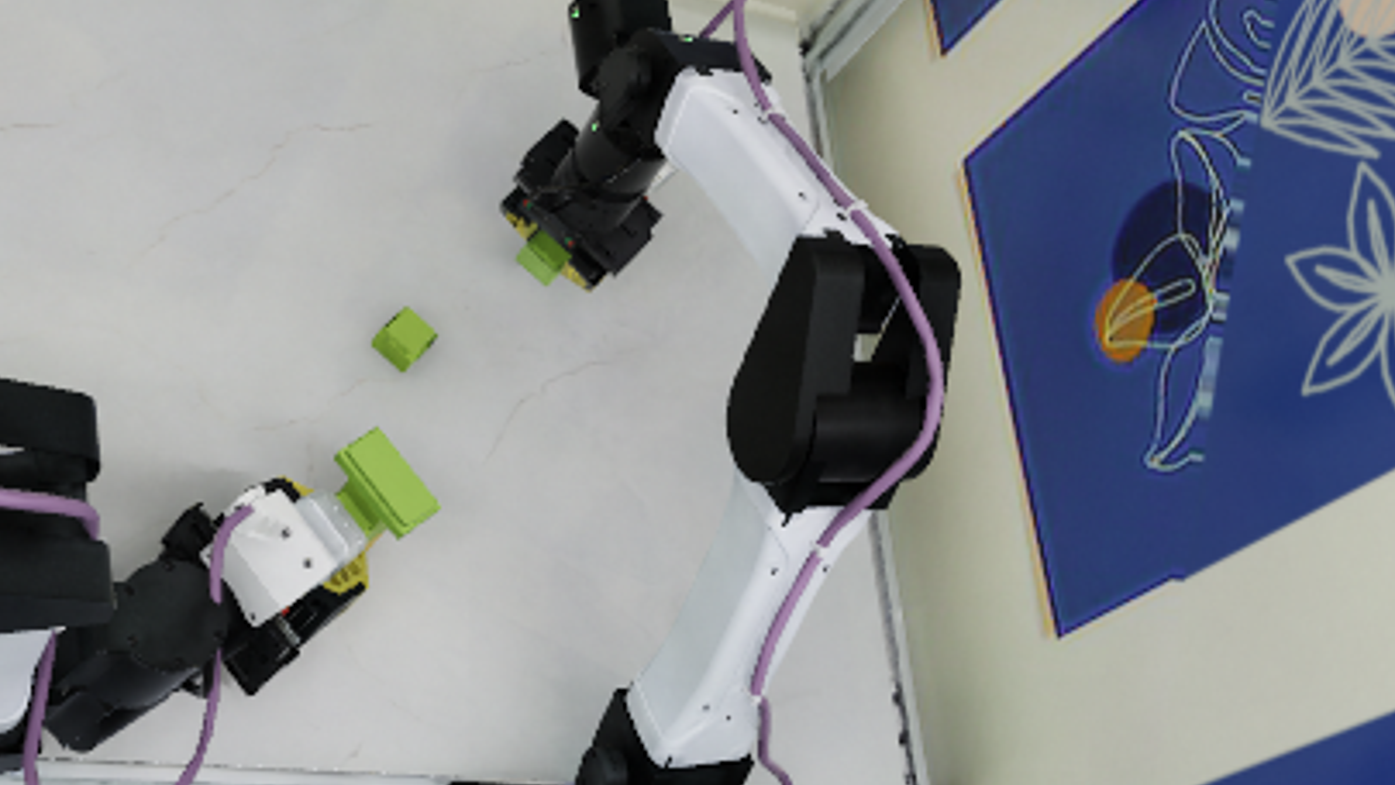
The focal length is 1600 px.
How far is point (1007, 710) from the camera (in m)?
1.161
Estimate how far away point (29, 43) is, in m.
1.117
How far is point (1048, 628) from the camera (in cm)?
114.1
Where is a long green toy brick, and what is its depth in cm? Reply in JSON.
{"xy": [363, 456], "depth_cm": 95.5}
